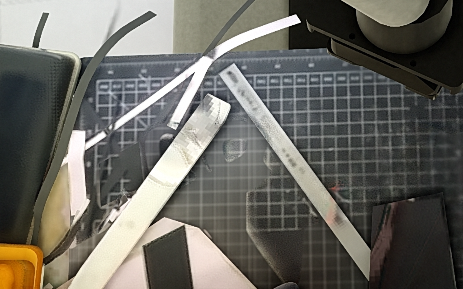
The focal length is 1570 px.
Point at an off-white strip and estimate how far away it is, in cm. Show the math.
Position in the image: (181, 154)
Edge pixels: (138, 189), (163, 207)
Size in pixels = √((163 - 138)² + (207 - 189)²) = 31 px
True size ≈ 2.3 cm
Depth = focal length · true size / size in pixels = 1570 · 2.3 / 31 = 116.5 cm
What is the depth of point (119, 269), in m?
1.126
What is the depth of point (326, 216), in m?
1.121
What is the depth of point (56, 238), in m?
1.141
